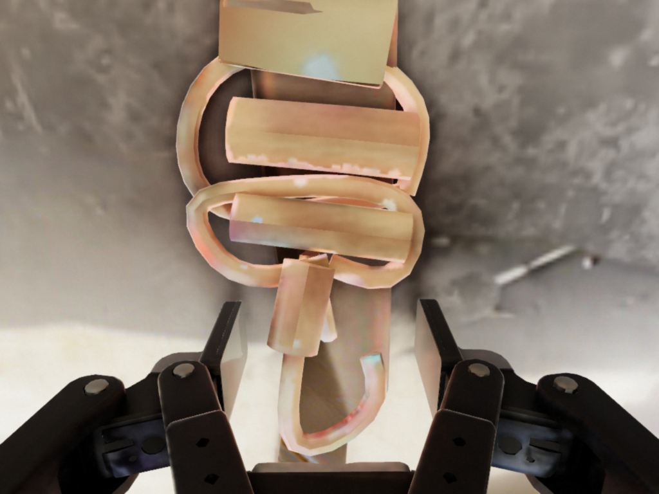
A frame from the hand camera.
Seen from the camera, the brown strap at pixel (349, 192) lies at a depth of 13.0 cm.
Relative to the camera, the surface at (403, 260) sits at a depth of 13.2 cm.
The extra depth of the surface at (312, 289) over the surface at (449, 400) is 2.6 cm.
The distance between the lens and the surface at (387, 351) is 16.8 cm.
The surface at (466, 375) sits 11.2 cm from the camera.
